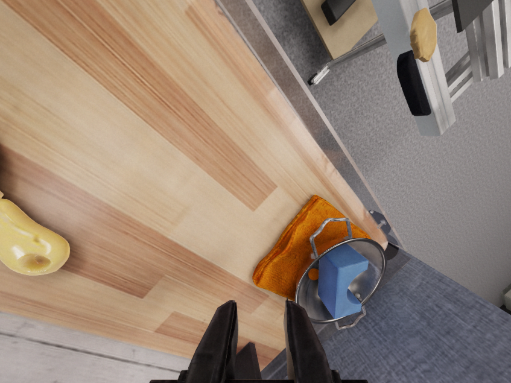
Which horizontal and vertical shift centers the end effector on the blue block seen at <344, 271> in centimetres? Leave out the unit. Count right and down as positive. +6.6, -0.2
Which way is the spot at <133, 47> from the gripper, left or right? left
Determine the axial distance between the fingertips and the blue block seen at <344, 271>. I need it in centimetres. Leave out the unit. 3.4
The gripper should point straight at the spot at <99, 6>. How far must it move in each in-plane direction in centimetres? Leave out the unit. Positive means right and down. -8.1, -16.7
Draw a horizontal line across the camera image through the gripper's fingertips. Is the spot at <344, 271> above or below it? above
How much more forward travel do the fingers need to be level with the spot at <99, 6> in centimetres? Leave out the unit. 3.7
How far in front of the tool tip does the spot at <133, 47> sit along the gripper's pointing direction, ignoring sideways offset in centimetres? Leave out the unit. 4.0
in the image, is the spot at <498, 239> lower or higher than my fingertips higher
